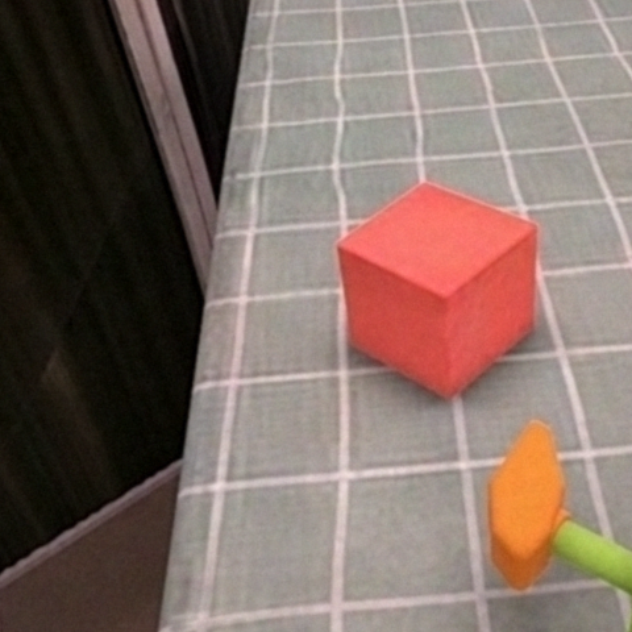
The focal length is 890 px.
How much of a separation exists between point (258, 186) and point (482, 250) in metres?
0.162

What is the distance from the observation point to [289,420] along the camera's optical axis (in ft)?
0.978

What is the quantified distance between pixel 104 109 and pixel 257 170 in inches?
13.99

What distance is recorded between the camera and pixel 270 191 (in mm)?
412

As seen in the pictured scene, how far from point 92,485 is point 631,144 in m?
0.678

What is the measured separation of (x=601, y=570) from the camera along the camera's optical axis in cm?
19.2

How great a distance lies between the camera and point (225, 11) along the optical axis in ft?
2.756

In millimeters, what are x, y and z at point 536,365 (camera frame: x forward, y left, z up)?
(301, -77, -17)

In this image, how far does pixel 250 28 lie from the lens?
555 millimetres

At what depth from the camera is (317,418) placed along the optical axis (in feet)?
0.974

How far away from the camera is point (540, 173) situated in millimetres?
395

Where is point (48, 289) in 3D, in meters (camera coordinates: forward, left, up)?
(0.784, 0.220, 0.021)

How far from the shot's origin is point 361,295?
0.299m

